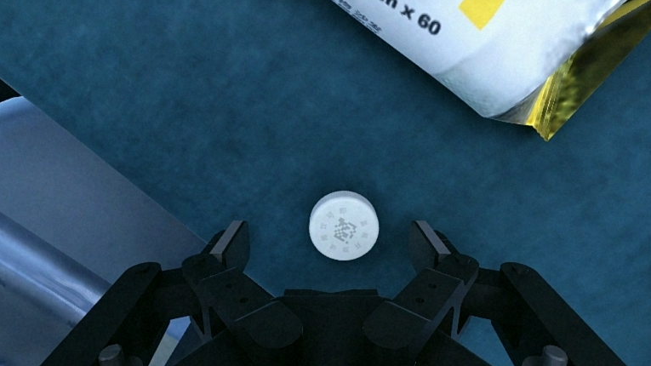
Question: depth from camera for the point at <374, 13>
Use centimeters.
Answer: 12.2 cm

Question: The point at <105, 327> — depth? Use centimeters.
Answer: 8.5 cm

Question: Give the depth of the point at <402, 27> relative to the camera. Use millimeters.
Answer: 121 mm

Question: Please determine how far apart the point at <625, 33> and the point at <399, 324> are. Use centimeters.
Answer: 16.7 cm

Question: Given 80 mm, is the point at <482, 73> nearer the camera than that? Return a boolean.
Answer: false

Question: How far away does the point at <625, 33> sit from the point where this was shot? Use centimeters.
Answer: 13.8 cm

